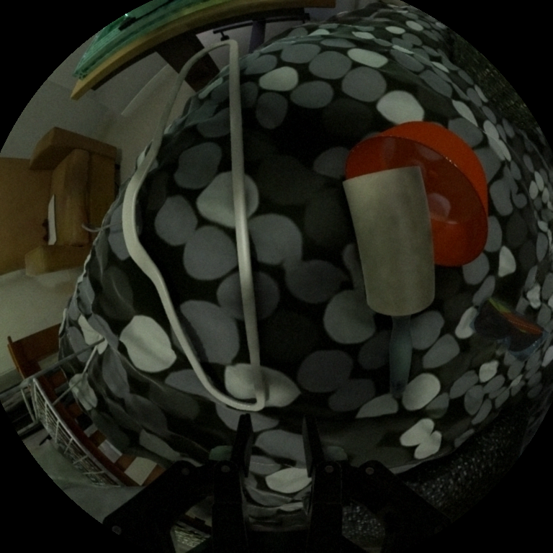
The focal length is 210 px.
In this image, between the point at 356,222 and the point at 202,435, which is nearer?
the point at 356,222

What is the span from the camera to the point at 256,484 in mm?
238

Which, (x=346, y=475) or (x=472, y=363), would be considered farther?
(x=472, y=363)

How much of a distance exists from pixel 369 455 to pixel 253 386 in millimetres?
203

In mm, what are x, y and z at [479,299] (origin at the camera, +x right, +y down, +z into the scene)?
(233, 27, 157)

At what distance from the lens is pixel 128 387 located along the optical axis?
0.24m

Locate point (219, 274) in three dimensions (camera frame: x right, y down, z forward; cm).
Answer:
(-5.2, -0.2, 18.6)

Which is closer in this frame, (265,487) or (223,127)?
(223,127)

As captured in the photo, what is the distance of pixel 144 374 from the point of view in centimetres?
21.1

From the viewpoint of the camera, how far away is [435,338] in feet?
0.58

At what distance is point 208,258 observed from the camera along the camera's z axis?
0.19 metres

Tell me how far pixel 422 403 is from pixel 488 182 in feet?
0.91

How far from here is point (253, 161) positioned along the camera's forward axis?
0.16 metres

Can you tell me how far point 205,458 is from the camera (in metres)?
0.27

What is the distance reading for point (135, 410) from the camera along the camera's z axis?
0.24 metres

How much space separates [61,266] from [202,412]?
1.05m

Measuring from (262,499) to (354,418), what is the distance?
1.053 ft
